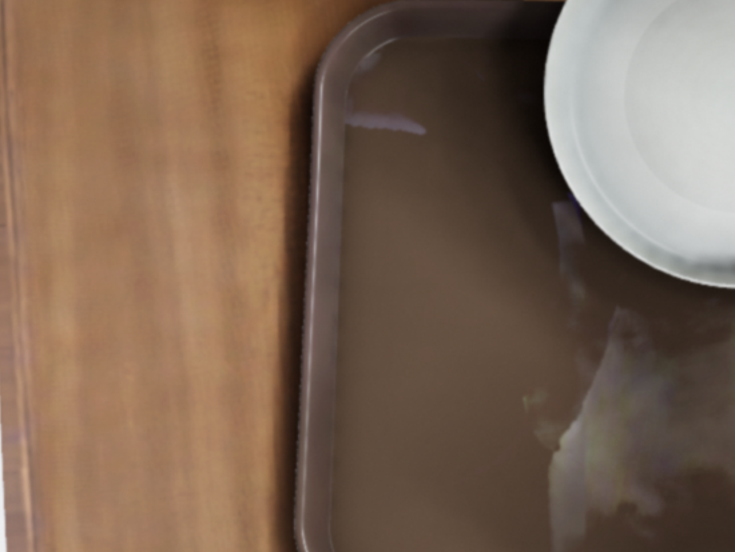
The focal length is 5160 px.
Depth of the spot at x=643, y=265 from the viewer?
Answer: 2.41 m
Estimate the distance between the camera and the spot at x=580, y=263.
Answer: 2.41 m
If you measured straight from the spot at x=62, y=427 to the spot at x=0, y=226 with a ruler, what would you get?
Answer: 0.10 m
distance camera the spot at x=62, y=427
Answer: 2.41 m
